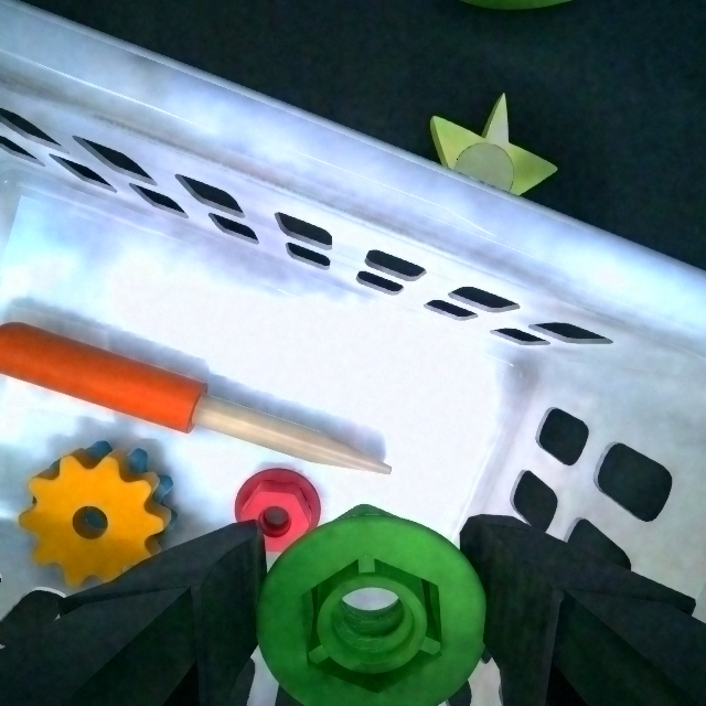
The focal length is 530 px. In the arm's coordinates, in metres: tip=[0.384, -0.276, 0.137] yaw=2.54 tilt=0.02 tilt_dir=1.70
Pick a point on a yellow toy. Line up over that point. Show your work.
Yellow toy: at (63, 514)
Spot straight below the gripper: (353, 396)
Error right in the picture ≈ -0.106 m
Error up in the picture ≈ -0.040 m
Picture right, in the arm's axes = (cos(yaw), sin(yaw)) = (cos(2.54), sin(2.54)) = (-0.824, 0.566)
Picture up, in the arm's axes = (-sin(yaw), cos(yaw)) = (-0.566, -0.824)
Move = error right × picture right + error up × picture up = -0.106 × (-0.824, 0.566) + (-0.040) × (-0.566, -0.824) = (0.110, -0.027) m
New position = tip + move = (0.384, -0.276) + (0.110, -0.027) = (0.494, -0.303) m
Length of the move = √(0.110² + (-0.027)²) = 0.113 m
Already lined up (within 0.02 m)? 0.113 ≥ 0.02, so no
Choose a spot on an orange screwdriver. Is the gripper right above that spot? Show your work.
Orange screwdriver: at (180, 412)
Spot straight below the gripper: (353, 396)
Error right in the picture ≈ -0.061 m
Error up in the picture ≈ -0.001 m
Picture right, in the arm's axes = (cos(yaw), sin(yaw)) = (cos(2.54), sin(2.54)) = (-0.824, 0.566)
Picture up, in the arm's axes = (-sin(yaw), cos(yaw)) = (-0.566, -0.824)
Move = error right × picture right + error up × picture up = -0.061 × (-0.824, 0.566) + (-0.001) × (-0.566, -0.824) = (0.051, -0.034) m
New position = tip + move = (0.384, -0.276) + (0.051, -0.034) = (0.435, -0.310) m
Length of the move = √(0.051² + (-0.034)²) = 0.061 m
Lined up (within 0.02 m)? 0.061 ≥ 0.02, so no
